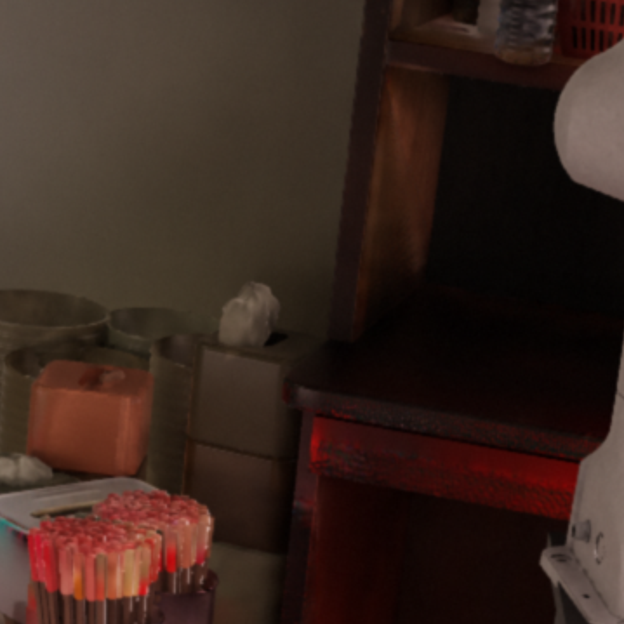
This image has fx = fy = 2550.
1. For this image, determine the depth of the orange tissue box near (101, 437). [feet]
8.2
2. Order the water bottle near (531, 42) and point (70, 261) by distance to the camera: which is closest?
water bottle near (531, 42)
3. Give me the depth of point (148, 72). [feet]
10.5
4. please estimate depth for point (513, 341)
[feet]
8.5
